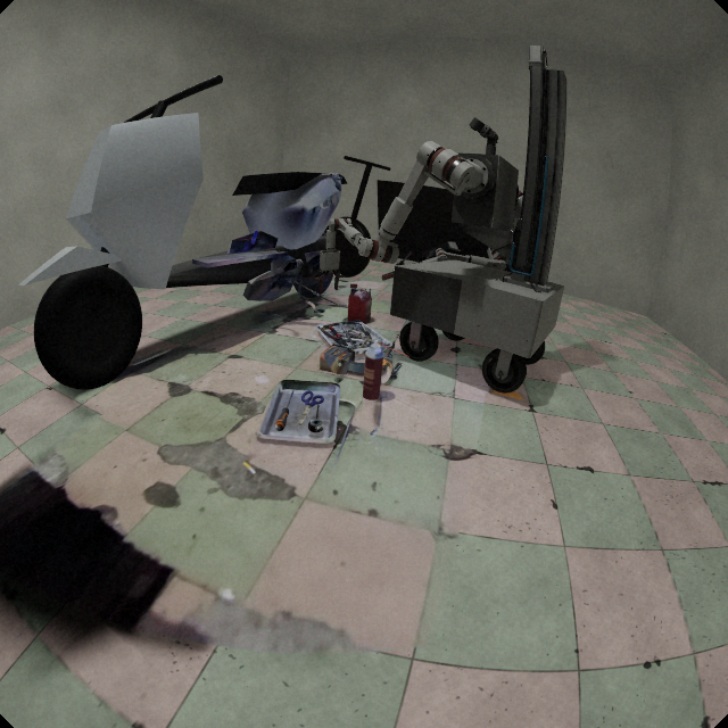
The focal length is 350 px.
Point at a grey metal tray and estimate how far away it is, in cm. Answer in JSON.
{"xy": [329, 416], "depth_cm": 101.7}
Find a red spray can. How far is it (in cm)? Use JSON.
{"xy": [372, 383], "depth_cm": 110.1}
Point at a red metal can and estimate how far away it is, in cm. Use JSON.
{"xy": [360, 309], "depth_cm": 178.6}
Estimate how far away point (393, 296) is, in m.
1.306
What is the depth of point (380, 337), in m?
1.581
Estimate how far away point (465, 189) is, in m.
1.082
